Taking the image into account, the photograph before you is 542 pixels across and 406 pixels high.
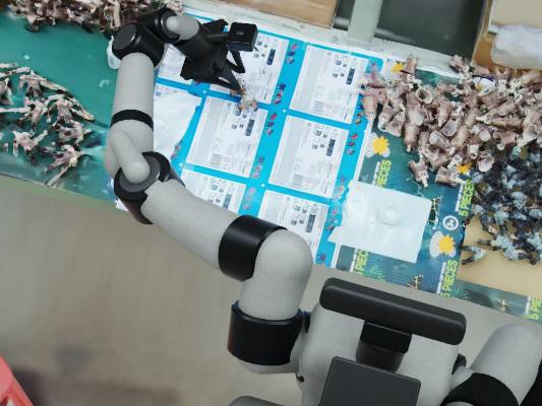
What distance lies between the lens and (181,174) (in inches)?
92.04

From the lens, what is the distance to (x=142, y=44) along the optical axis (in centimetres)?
215.2

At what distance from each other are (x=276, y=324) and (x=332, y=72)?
0.72 metres

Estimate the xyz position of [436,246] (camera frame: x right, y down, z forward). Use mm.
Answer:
(268, 70, 2301)

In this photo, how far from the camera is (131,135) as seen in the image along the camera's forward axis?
80.20 inches

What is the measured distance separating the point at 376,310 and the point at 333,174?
2.193 ft

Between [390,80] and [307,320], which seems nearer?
[307,320]

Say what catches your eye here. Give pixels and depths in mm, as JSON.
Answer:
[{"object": "dark green printed sheet", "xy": [378, 156], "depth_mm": 2369}, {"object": "pale flat sheet", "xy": [362, 216], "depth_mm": 2315}]

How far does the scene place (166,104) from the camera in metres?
2.38

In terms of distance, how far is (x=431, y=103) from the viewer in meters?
2.38

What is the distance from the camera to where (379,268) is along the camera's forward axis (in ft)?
7.48

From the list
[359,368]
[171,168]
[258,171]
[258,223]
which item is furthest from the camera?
[258,171]

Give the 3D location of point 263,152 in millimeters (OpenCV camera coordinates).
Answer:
(-12, -84, 2362)

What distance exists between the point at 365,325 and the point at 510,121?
30.25 inches

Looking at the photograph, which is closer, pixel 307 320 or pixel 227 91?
pixel 307 320

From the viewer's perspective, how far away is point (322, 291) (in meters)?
1.72

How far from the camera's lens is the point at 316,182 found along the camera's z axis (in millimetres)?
2343

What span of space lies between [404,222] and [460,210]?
97 millimetres
